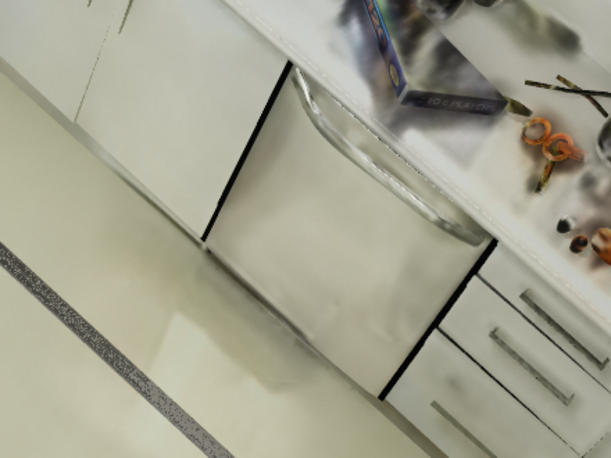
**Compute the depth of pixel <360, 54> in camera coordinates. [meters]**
3.79 meters

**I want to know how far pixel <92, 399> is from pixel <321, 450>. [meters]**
0.57 meters

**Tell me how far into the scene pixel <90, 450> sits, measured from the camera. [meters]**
3.94 meters

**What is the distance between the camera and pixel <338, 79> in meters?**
3.72 meters

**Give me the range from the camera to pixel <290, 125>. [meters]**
3.88 meters

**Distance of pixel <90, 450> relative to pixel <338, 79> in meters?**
1.03 meters

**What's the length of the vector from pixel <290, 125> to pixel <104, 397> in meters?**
0.78 meters

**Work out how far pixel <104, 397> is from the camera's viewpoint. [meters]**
4.04 meters

